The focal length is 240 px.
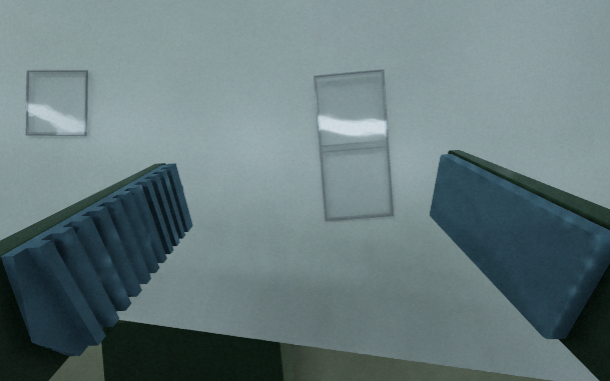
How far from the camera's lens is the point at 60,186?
185 mm

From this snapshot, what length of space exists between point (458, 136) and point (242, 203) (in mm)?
169

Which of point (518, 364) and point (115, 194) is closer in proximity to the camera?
point (115, 194)

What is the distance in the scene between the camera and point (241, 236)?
18.2 cm

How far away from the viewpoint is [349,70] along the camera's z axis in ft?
0.60

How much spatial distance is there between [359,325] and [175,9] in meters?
0.28

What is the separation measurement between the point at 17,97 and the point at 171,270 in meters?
0.18

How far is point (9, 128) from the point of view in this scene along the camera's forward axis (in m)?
0.19

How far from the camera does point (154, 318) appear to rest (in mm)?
182

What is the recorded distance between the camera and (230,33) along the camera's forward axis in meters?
0.18

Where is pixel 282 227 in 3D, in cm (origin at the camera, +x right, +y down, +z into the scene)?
(-1.7, 2.8, 18.1)

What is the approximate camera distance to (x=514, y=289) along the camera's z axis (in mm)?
51

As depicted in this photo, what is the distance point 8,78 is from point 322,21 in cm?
25.0

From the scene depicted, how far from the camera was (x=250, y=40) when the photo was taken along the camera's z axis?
0.602 feet

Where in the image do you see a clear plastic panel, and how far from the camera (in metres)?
[346, 109], 0.174 metres

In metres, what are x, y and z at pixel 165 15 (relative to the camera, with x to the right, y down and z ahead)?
(-0.109, -0.136, 0.185)
